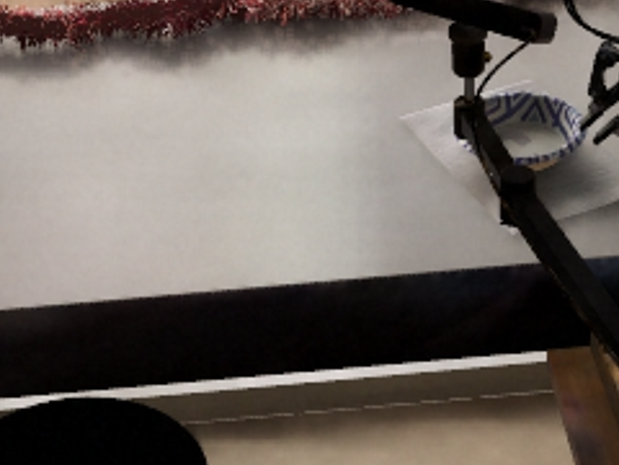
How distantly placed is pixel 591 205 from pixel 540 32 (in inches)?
17.17

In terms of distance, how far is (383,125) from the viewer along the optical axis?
2.61 metres

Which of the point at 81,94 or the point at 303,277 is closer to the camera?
the point at 303,277

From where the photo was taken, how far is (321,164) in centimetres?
254.9

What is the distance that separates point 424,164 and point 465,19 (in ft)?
1.53

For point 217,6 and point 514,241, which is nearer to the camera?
point 514,241

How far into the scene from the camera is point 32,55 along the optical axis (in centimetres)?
279.1

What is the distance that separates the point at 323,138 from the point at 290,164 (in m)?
0.07

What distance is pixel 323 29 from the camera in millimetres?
2802

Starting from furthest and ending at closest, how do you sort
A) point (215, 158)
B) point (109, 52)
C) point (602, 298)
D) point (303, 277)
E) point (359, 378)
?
point (359, 378) > point (109, 52) > point (215, 158) > point (303, 277) > point (602, 298)

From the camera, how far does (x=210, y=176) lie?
2540 mm

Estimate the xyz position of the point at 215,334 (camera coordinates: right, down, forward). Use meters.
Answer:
(-0.103, 0.111, 2.393)

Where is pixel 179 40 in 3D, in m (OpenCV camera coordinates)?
(-0.167, -0.246, 2.802)

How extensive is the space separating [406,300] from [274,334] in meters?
0.15

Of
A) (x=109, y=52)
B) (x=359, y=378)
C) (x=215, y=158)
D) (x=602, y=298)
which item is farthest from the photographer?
(x=359, y=378)

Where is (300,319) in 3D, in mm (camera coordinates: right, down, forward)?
(-10, 94, 2389)

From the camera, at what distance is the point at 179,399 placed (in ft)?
11.28

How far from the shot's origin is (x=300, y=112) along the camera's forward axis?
264.4 cm

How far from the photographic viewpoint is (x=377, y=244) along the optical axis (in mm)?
2413

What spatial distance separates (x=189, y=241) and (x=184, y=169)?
146mm

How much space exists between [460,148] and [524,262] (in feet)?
0.76

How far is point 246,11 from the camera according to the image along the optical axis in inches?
110.46
